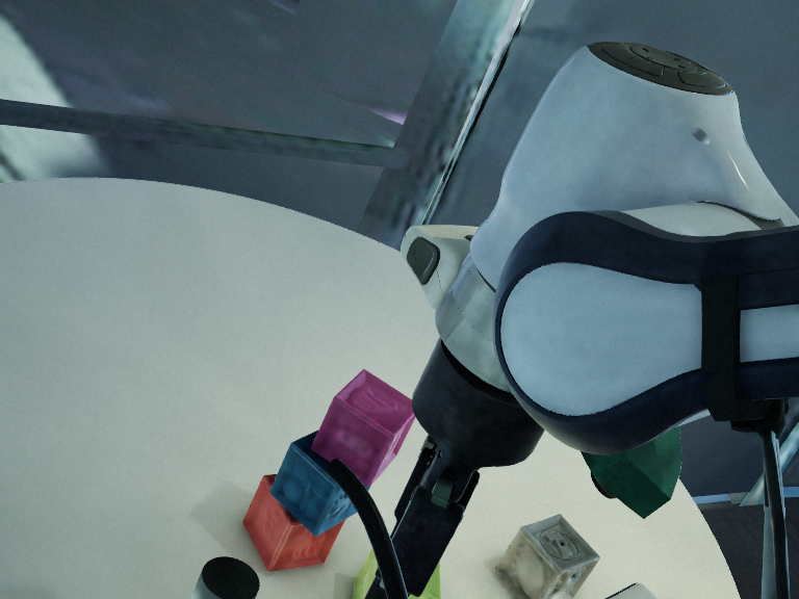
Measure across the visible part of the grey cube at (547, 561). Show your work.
Real span ≈ 7.6 cm
Opposite edges: (514, 592), (578, 533)
Apparent span = √((578 - 514)² + (592 - 533)²) = 87 px
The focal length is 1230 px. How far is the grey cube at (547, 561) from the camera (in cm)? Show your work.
Depth = focal length × real span / apparent span = 1230 × 7.6 / 87 = 107.4 cm
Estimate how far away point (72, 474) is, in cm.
98.7
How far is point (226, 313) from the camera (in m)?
1.251
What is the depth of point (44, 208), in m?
1.278
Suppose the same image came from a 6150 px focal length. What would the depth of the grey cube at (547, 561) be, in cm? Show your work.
Depth = focal length × real span / apparent span = 6150 × 7.6 / 87 = 537.2 cm
